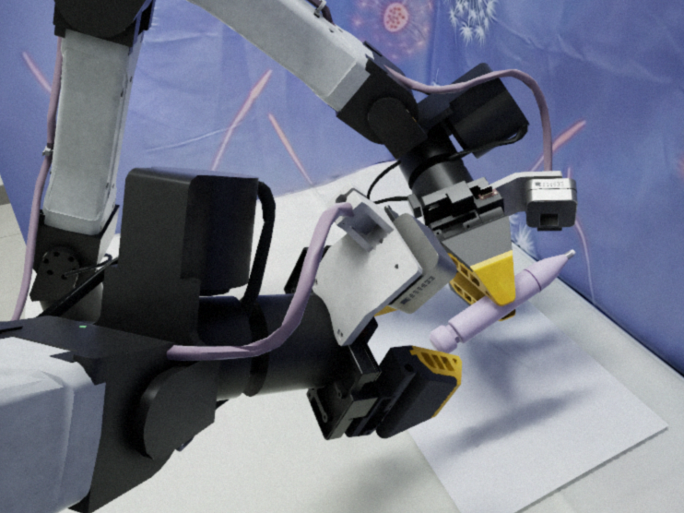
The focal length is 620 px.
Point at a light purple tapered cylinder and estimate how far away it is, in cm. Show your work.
Location: (532, 281)
Opposite edges: (452, 334), (574, 250)
Apparent size = sqrt((574 - 452)^2 + (334 - 250)^2) = 148 px
True size: about 12.4 cm
Distance from the camera = focal length * true size / apparent size = 620 * 12.4 / 148 = 51.9 cm
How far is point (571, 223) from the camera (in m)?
0.538
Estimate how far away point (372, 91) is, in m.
0.538
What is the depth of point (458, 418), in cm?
55.9
